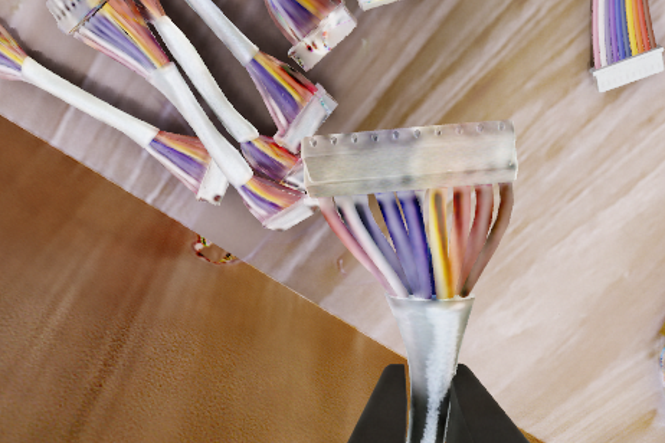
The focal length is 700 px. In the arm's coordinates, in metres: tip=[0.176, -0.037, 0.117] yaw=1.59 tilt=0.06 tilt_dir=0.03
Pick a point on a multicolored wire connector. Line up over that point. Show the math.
Multicolored wire connector: pixel (622, 5)
Going straight down, the gripper lands at: (407, 76)
Offset right in the picture: about 0.065 m
Offset up in the picture: about 0.025 m
Picture right, in the arm's axes = (cos(yaw), sin(yaw)) = (cos(1.59), sin(1.59)) = (-0.019, 1.000)
Picture up, in the arm's axes = (-sin(yaw), cos(yaw)) = (-1.000, -0.019)
Move = offset right * picture right + offset up * picture up = 0.065 * (-0.019, 1.000) + 0.025 * (-1.000, -0.019) = (-0.026, 0.065) m
Target = tip + move = (0.176, -0.037) + (-0.026, 0.065) = (0.150, 0.028) m
Distance to move = sqrt((-0.026)^2 + 0.065^2) = 0.070 m
Lined up already (within 0.02 m)? 0.070 >= 0.02, so no
